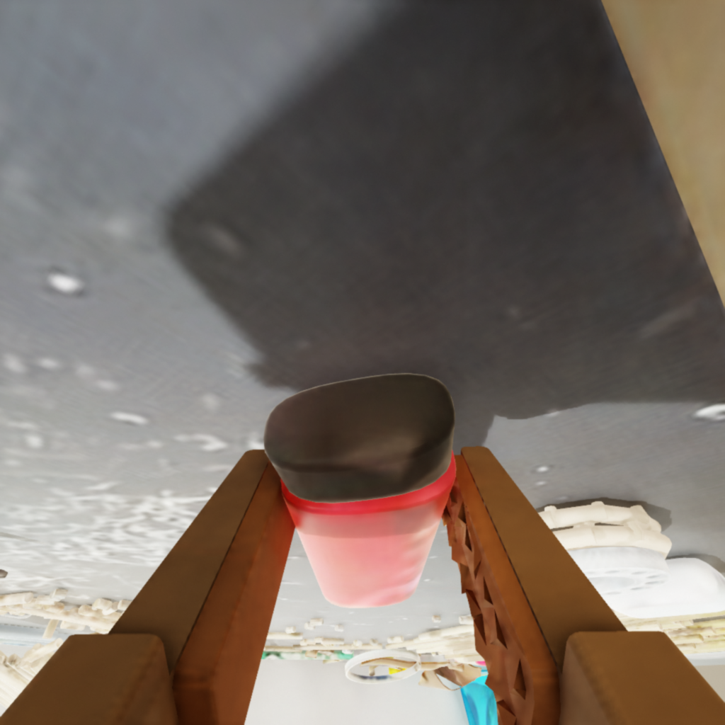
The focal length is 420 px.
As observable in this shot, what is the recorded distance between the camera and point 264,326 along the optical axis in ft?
0.221

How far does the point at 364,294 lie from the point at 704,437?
0.090 metres

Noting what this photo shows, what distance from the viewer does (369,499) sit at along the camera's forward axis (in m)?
0.052

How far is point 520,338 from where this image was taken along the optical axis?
0.070 meters

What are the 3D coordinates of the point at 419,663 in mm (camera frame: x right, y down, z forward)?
(65, 343, 474)

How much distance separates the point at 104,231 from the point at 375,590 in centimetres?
8.1

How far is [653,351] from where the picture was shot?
7.3 cm

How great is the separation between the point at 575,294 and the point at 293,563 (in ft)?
0.543

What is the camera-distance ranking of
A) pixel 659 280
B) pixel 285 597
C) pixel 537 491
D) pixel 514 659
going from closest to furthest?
pixel 514 659
pixel 659 280
pixel 537 491
pixel 285 597

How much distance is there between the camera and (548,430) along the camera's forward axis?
0.307 ft

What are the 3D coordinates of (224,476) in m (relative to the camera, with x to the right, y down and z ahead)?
(-0.037, 0.031, 0.112)

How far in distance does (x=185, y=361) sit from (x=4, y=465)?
7.3cm

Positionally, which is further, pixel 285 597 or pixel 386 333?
pixel 285 597

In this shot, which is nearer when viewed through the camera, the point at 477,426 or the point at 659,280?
the point at 659,280

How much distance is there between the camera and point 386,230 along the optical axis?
0.054 metres

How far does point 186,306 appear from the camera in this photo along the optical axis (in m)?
0.064

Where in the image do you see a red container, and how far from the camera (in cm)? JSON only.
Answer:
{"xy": [372, 541], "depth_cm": 6.3}

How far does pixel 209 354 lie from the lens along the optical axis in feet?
0.238
